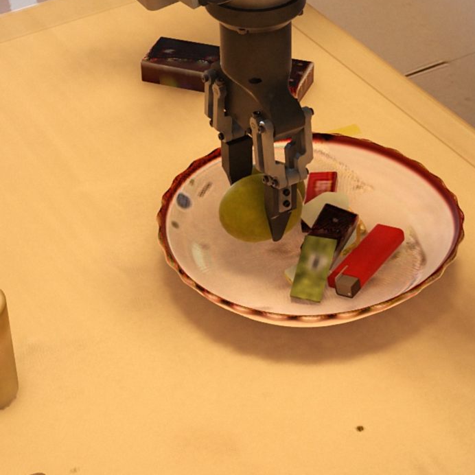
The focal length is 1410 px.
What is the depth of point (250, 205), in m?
1.022
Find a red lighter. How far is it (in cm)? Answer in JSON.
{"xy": [344, 275], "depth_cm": 104.1}
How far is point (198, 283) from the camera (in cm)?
101.1
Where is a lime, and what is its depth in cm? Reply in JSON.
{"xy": [236, 209], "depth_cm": 102.5}
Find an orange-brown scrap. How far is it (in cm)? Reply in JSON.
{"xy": [356, 240], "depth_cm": 106.2}
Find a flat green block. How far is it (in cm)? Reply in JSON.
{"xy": [309, 284], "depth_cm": 103.9}
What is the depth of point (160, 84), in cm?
130.1
